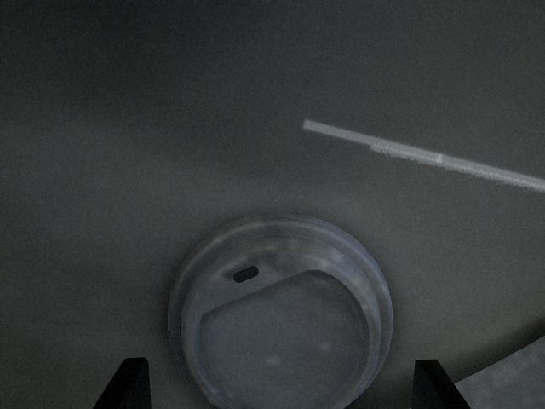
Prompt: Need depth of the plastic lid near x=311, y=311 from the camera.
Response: Around 150 millimetres

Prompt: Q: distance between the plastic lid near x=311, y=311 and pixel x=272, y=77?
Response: Around 88 millimetres

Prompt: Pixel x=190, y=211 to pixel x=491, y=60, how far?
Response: Around 125 millimetres

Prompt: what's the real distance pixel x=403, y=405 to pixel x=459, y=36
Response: Around 152 millimetres

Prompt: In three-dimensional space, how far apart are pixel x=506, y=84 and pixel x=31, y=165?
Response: Around 180 millimetres

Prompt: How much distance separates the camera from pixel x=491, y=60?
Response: Around 144 millimetres

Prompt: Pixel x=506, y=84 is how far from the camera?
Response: Around 146 millimetres

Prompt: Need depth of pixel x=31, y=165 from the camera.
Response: Around 152 millimetres

